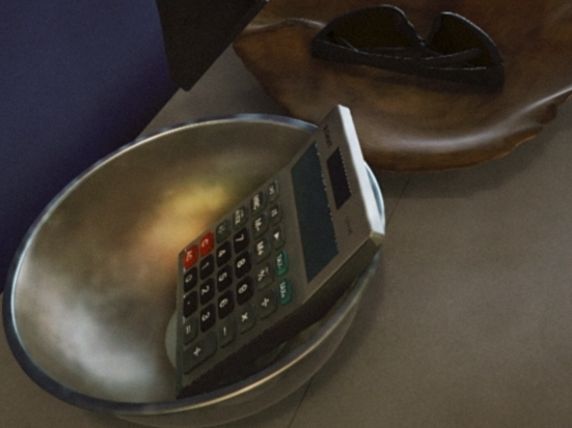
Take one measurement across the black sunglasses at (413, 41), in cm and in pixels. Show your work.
Real span ≈ 12.7 cm
Opposite edges: (324, 27), (501, 55)
Span in the image = √((501 − 324)² + (55 − 27)²) = 179 px
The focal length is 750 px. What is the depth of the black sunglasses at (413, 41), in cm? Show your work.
Distance = focal length × real span / span in the image = 750 × 12.7 / 179 = 53.2 cm
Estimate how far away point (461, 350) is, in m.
0.38
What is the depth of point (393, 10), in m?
0.55
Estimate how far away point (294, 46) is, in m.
0.56
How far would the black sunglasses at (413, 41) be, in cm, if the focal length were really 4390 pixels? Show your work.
Distance = focal length × real span / span in the image = 4390 × 12.7 / 179 = 311.5 cm
